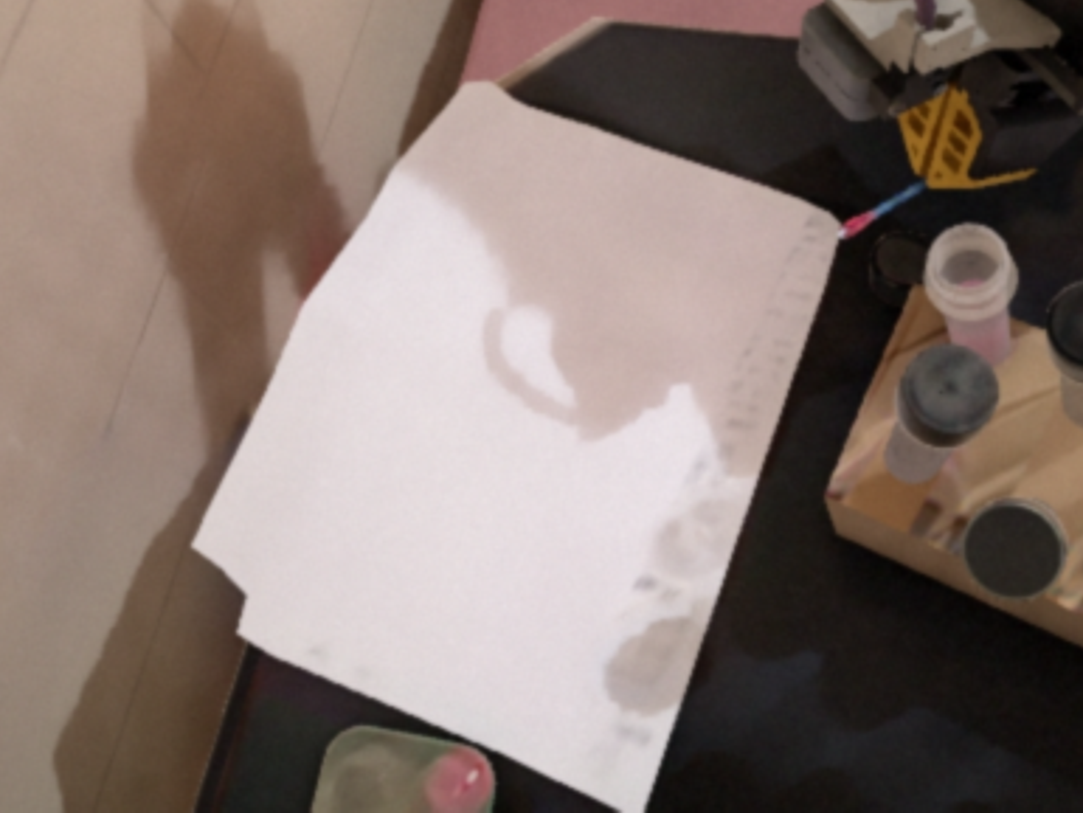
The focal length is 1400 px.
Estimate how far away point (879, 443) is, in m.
0.552
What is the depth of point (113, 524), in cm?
93.2
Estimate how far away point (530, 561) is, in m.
0.639
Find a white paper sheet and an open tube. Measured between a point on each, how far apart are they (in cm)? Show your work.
White paper sheet: pixel (583, 414), depth ≈ 66.4 cm
Open tube: pixel (969, 254), depth ≈ 50.1 cm
Offset across the image ≈ 14.8 cm
Depth offset = 66.4 - 50.1 = 16.3 cm
Distance = √(offset across the image² + depth offset²) = √(14.8² + 16.3²) = 22.0 cm
